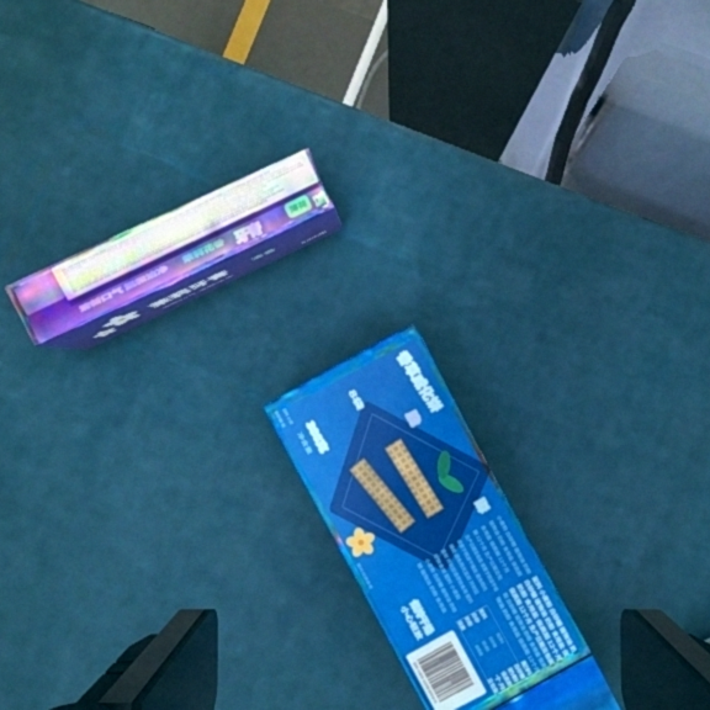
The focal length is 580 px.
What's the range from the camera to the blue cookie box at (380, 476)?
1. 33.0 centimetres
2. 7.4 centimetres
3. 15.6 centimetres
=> 1. 33.0 centimetres
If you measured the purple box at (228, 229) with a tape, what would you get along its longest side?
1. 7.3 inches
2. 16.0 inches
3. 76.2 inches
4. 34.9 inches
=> 1. 7.3 inches
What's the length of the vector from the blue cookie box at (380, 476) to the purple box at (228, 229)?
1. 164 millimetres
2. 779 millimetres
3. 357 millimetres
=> 1. 164 millimetres
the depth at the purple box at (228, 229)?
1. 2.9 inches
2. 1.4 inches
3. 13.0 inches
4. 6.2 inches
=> 3. 13.0 inches
